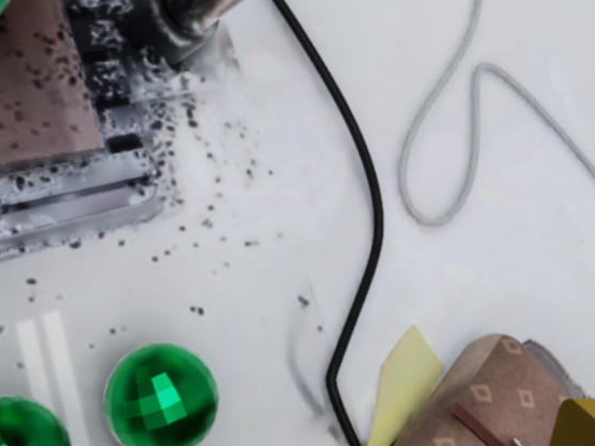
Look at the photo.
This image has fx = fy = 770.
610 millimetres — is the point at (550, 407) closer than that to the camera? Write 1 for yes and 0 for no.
1
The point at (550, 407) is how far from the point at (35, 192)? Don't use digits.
three hundred thirty-two millimetres
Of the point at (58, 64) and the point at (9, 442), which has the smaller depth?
the point at (9, 442)
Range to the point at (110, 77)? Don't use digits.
three hundred sixty-five millimetres
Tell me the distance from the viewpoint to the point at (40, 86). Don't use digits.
three hundred twenty-eight millimetres
